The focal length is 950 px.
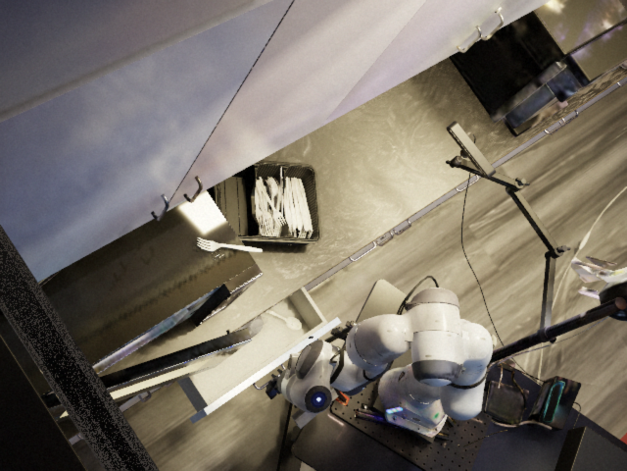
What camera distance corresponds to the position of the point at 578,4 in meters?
2.860

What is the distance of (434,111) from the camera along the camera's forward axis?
3055mm

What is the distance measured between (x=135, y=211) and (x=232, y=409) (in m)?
1.603

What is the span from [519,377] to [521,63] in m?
0.965

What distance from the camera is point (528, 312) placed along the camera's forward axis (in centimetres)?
397.9

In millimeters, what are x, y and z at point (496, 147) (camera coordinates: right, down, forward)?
(597, -287, 3099)

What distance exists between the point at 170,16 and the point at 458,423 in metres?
1.910

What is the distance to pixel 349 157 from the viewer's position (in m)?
2.878

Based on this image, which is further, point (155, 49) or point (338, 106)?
point (338, 106)

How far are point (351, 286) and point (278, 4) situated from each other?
8.055 feet

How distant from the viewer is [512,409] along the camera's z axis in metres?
2.847

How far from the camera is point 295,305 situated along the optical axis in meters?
2.833

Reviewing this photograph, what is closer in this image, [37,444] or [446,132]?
[37,444]

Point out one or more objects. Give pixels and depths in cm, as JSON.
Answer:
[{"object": "white fork", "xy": [238, 247], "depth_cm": 225.9}, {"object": "cabinet door", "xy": [316, 73], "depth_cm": 181.2}]

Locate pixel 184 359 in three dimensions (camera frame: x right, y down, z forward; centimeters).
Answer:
(-29.0, 27.9, 213.1)

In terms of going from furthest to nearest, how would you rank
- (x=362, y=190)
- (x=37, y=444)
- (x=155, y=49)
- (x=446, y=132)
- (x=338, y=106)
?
(x=446, y=132) → (x=362, y=190) → (x=338, y=106) → (x=37, y=444) → (x=155, y=49)

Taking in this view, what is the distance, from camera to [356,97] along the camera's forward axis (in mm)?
2269

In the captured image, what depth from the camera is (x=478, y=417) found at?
280.3 centimetres
